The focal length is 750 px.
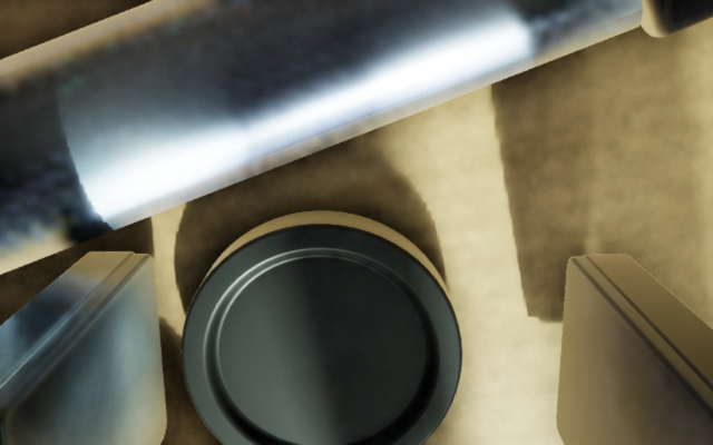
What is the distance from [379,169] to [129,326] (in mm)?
32

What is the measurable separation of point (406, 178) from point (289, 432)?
1.30 inches

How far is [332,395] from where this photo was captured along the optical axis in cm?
8.8

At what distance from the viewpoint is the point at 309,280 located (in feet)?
0.277

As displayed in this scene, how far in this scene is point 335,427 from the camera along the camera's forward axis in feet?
0.292

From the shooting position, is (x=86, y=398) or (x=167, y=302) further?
(x=167, y=302)

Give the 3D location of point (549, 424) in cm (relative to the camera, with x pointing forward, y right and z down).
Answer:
(9.5, 2.4, 2.6)

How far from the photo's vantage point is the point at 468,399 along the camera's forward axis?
0.310ft

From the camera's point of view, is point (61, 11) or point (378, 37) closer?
point (378, 37)

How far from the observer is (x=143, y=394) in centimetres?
7.8

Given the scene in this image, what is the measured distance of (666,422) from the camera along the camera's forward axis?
0.055m

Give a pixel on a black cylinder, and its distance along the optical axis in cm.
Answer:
(322, 353), 8.7 cm

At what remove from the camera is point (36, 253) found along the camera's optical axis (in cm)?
7.2

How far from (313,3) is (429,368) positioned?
4.4cm

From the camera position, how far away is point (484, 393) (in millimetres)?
94

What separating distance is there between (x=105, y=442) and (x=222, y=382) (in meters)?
0.022

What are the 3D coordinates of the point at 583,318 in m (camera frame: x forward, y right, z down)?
(0.076, 0.023, 0.010)
